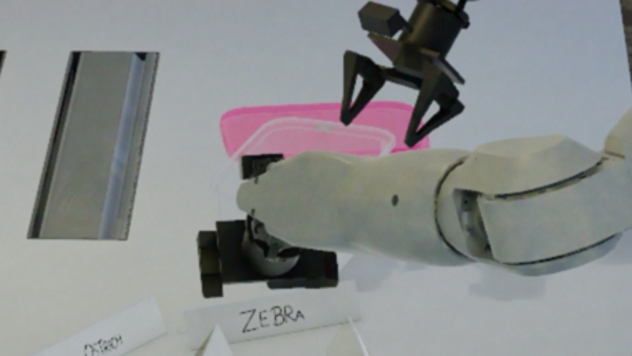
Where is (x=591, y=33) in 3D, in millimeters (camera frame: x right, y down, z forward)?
(359, -188, 5003)

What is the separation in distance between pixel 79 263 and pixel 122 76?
0.587 m

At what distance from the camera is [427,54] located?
4.209 meters

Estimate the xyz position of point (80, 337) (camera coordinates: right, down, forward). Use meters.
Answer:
(-0.249, 0.169, 4.051)

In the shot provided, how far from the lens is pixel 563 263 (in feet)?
10.641

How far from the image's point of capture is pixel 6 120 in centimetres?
471.7

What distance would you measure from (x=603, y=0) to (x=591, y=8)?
0.122ft

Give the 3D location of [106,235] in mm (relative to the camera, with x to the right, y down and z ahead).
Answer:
(-241, 66, 4406)

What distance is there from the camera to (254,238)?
3642mm

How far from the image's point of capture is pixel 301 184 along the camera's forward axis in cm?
354.4

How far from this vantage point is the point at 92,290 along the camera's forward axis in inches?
167.13

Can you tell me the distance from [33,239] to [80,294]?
16.4 centimetres

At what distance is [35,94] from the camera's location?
4.799m

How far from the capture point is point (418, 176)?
3384mm

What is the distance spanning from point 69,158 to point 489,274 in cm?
59.5

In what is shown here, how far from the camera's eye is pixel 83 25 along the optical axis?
502.8cm

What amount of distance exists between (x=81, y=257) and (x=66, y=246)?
0.119ft

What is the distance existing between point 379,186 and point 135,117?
4.366 ft
